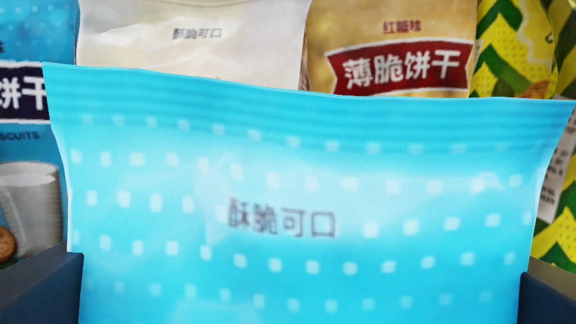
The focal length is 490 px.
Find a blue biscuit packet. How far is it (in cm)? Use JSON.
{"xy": [325, 270], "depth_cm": 8.6}
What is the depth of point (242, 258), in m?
0.088
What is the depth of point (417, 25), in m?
0.230
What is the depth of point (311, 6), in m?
0.227
